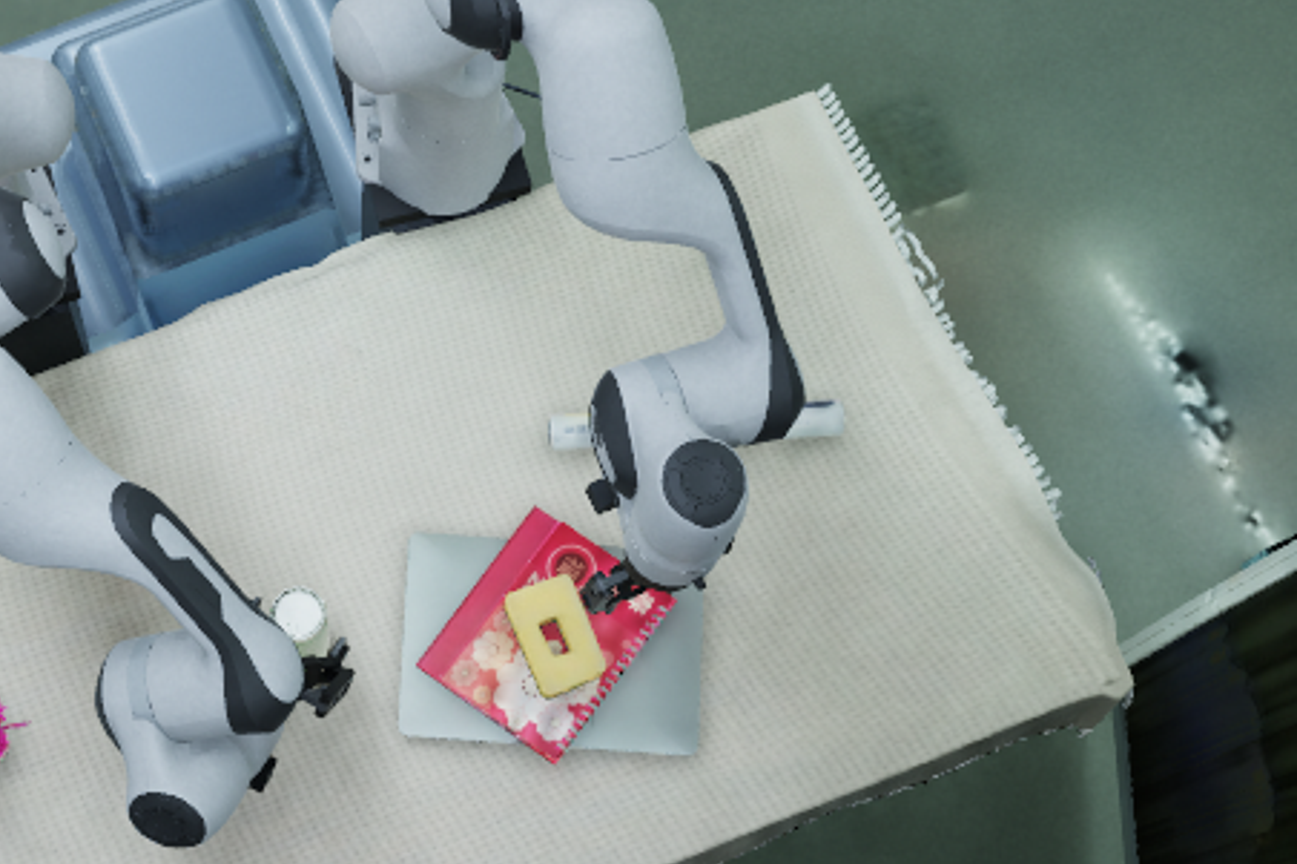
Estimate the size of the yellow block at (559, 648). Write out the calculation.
Real size ~ 11.4 cm
Edges: (533, 584), (576, 688)
Size in pixels = sqrt((576 - 533)**2 + (688 - 584)**2) = 113 px
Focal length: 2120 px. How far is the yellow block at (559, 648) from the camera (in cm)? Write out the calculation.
Distance from the camera = focal length * real size / size in pixels = 2120 * 11.4 / 113 = 213.9 cm
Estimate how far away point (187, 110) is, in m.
2.295
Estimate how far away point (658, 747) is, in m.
2.138
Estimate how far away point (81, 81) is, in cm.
232.5
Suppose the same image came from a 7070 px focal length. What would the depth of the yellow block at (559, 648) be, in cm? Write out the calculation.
Distance from the camera = focal length * real size / size in pixels = 7070 * 11.4 / 113 = 713.3 cm
